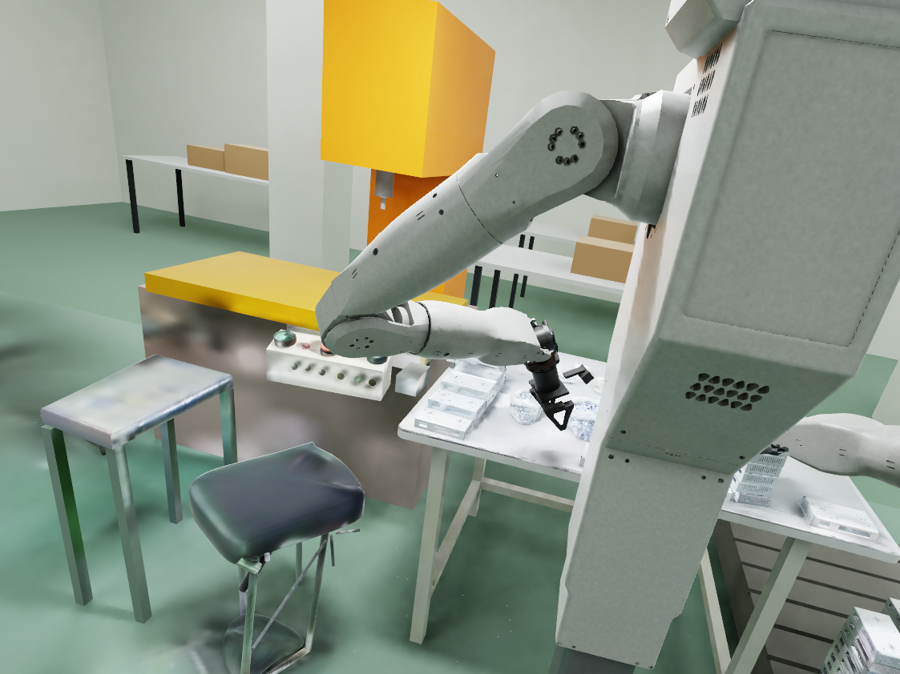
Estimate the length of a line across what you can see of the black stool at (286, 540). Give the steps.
Physical size ≈ 59.5 cm
Edges: (266, 454), (311, 648)
Size in the image = √((311 - 266)² + (648 - 454)²) = 199 px
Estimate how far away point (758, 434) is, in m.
0.604
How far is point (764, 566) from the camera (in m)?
2.016
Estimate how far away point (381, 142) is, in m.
1.707
